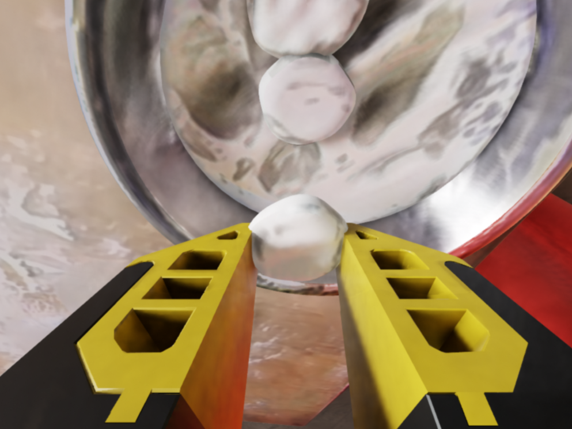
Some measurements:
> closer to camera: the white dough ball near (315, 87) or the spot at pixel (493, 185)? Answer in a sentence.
The white dough ball near (315, 87) is closer to the camera.
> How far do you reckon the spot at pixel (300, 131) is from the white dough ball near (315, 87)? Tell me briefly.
About 15 mm, straight-line.
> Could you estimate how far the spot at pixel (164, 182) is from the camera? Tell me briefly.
Roughly 101 mm.
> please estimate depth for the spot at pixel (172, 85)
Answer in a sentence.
That's 92 mm.
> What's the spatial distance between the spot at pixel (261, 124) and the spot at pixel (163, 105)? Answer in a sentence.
They're about 33 mm apart.
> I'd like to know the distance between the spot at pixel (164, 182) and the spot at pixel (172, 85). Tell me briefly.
Roughly 32 mm.
